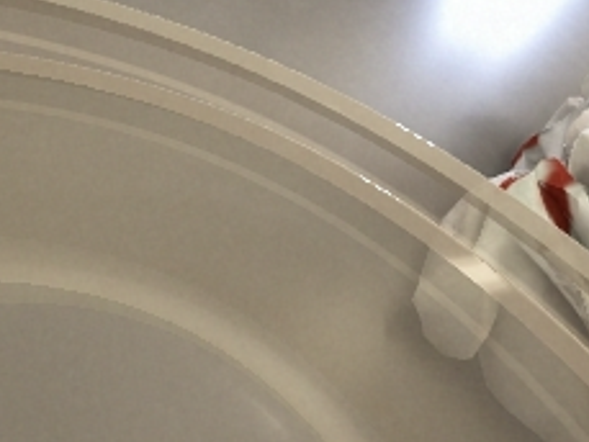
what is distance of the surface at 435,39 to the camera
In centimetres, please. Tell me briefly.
I'd estimate 23.3 centimetres.

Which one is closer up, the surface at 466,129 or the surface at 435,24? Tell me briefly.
The closer one is the surface at 466,129.

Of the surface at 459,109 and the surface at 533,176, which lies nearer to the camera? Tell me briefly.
It's the surface at 533,176.

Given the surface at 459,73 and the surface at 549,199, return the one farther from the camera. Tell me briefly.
The surface at 459,73, by depth.

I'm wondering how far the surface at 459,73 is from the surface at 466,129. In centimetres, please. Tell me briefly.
Approximately 4.3 centimetres.

